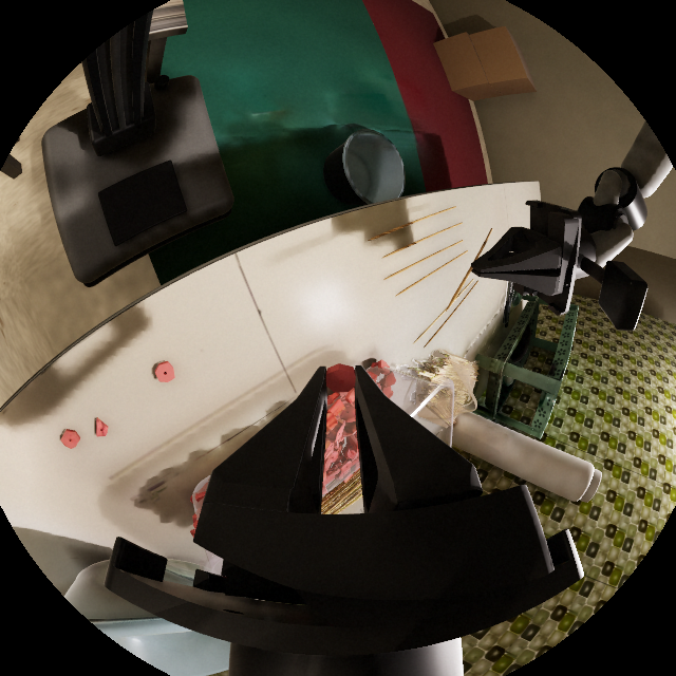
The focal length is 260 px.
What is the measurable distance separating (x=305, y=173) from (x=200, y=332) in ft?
3.101

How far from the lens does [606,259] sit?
0.495ft

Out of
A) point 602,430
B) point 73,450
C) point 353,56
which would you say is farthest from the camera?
point 353,56

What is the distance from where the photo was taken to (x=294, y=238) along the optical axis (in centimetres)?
19.2

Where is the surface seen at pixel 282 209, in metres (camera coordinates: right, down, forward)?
(-0.203, -0.470, 0.858)

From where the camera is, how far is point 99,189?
0.347 metres

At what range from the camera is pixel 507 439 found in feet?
1.311

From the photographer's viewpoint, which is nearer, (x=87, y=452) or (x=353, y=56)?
(x=87, y=452)

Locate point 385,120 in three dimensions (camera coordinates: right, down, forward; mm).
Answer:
(244, -1129, 1005)

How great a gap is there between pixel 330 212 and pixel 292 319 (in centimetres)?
91.8

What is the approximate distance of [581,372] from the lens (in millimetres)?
512

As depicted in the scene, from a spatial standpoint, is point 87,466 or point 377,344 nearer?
point 87,466

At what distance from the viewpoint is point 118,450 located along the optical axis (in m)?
0.137

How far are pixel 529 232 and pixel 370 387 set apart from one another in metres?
0.216

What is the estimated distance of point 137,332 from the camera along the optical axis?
13.7cm

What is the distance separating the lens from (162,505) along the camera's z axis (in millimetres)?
165

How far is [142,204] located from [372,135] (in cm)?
86.3

